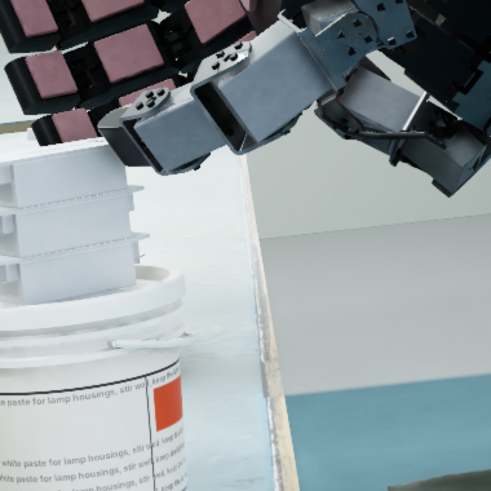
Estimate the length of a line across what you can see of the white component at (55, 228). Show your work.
Real size ≈ 2.3 cm
Edge pixels: (52, 203), (59, 251)
Apparent size = √((59 − 52)² + (251 − 203)²) = 49 px
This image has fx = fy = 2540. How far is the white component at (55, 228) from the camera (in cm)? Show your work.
Depth = focal length × real size ÷ apparent size = 2540 × 2.3 ÷ 49 = 119.2 cm
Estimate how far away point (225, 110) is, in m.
1.154
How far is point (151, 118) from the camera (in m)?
1.152
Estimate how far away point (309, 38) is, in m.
1.121
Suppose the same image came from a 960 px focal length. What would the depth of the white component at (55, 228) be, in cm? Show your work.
Depth = focal length × real size ÷ apparent size = 960 × 2.3 ÷ 49 = 45.1 cm
